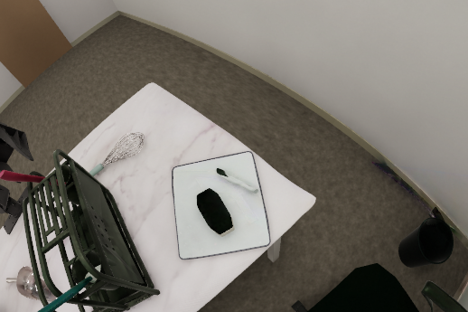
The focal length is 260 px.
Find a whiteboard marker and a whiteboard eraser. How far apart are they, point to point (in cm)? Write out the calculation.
Whiteboard marker: pixel (221, 174), depth ≈ 64.6 cm
Whiteboard eraser: pixel (213, 219), depth ≈ 58.9 cm
Difference across the image ≈ 10.7 cm
Depth difference = 64.6 − 58.9 = 5.7 cm
Total distance = √(difference across the image² + depth difference²) = √(10.7² + 5.7²) = 12.1 cm
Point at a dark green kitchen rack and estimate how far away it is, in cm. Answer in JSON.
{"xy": [112, 232], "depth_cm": 57.6}
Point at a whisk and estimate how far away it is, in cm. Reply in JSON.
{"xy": [98, 167], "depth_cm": 77.0}
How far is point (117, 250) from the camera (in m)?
0.540
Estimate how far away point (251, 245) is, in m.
0.566
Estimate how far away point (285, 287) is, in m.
1.133
